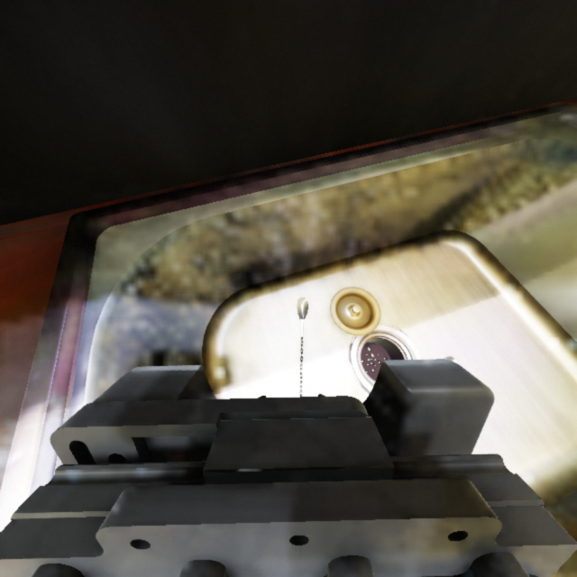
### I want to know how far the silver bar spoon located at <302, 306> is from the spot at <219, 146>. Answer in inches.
9.2 inches

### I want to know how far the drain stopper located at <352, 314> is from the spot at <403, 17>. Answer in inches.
11.7 inches

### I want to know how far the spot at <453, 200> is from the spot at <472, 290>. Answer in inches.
6.4 inches

